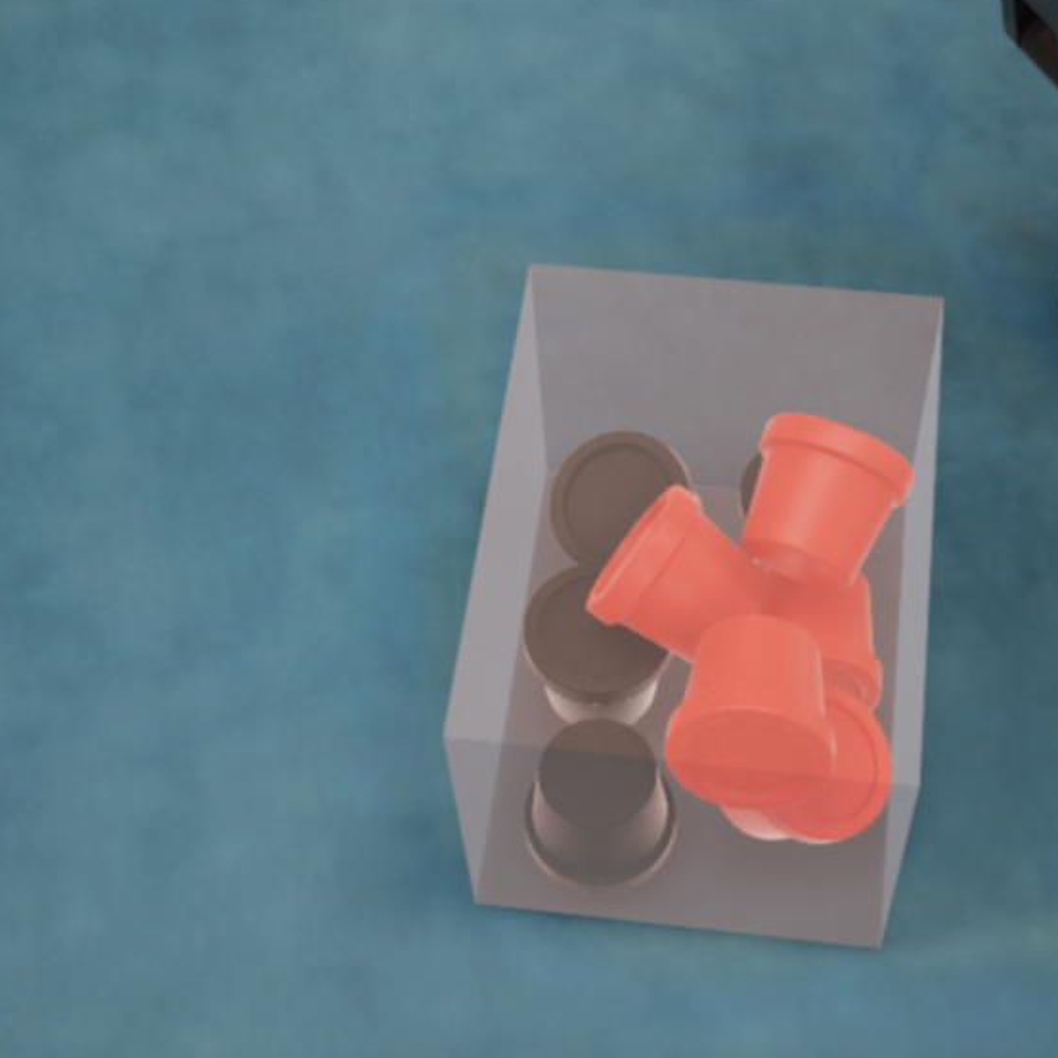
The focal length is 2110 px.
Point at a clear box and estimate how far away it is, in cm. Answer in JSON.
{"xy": [727, 737], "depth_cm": 37.2}
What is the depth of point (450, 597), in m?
0.48
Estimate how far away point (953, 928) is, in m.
0.43
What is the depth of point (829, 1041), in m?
0.42
